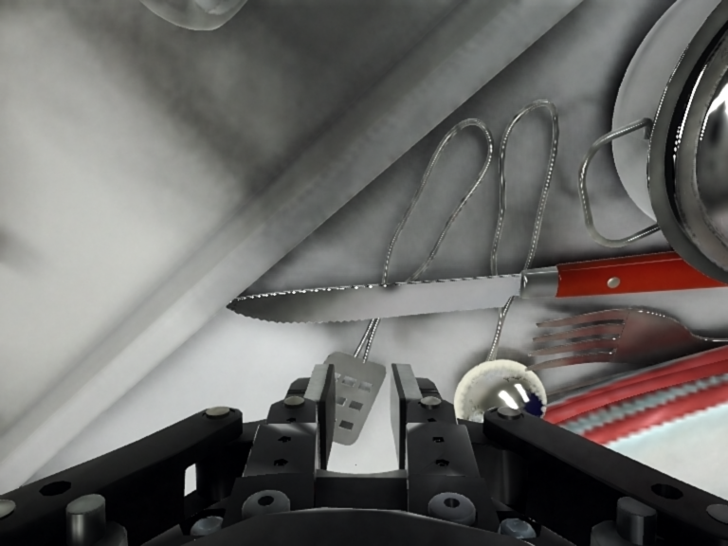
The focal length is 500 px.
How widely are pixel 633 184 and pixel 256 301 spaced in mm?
138

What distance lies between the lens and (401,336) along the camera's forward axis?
0.208m

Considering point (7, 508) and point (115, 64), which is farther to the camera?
point (115, 64)

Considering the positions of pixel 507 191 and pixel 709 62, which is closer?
pixel 709 62

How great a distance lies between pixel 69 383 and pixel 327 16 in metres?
0.168

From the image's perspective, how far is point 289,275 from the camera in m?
0.196

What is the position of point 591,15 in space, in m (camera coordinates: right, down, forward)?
(0.070, -0.080, 0.155)

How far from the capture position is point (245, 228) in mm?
165

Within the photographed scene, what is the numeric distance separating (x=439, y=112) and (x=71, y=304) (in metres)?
0.157

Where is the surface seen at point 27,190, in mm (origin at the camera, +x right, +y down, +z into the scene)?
(-118, -29, 176)

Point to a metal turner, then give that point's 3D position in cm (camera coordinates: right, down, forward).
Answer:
(355,363), at (-0.3, 3.8, 21.1)

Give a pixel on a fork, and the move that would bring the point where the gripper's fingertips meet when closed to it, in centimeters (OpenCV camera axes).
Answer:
(637, 334), offset (11.1, -1.7, 2.9)

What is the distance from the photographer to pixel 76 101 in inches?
6.40

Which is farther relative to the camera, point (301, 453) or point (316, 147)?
point (316, 147)

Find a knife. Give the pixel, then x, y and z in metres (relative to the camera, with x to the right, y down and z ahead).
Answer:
(387,295), at (0.009, 0.009, 0.192)

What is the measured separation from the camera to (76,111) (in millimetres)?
164

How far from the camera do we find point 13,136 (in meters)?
0.168

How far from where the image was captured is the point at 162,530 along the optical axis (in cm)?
10.3

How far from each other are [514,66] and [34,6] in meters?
0.149

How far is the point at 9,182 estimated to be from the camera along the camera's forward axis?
17.5 centimetres
